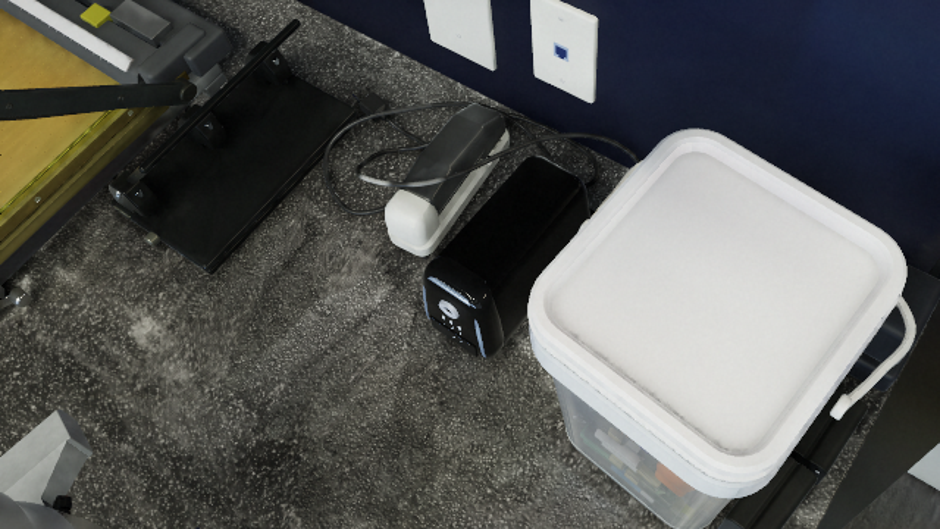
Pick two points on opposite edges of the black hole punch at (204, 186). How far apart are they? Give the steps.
Physical size ≈ 24.5 cm
Endpoints: (147, 242), (311, 85)
Size in the image = √((311 − 147)² + (242 − 85)²) = 227 px
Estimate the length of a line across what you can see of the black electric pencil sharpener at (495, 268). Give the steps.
Physical size ≈ 18.5 cm
Endpoints: (443, 333), (572, 173)
Size in the image = √((572 − 443)² + (333 − 173)²) = 206 px
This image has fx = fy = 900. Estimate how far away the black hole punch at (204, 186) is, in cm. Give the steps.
Depth = focal length × physical size / size in the image = 900 × 24.5 / 227 = 97.1 cm
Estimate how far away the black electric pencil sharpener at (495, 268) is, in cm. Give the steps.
Depth = focal length × physical size / size in the image = 900 × 18.5 / 206 = 80.8 cm
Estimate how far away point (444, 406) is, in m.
0.82
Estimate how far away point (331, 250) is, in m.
0.91
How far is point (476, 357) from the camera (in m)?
0.84
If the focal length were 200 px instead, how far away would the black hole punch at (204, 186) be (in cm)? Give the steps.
Depth = focal length × physical size / size in the image = 200 × 24.5 / 227 = 21.6 cm
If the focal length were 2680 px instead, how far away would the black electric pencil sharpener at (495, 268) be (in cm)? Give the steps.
Depth = focal length × physical size / size in the image = 2680 × 18.5 / 206 = 240.7 cm
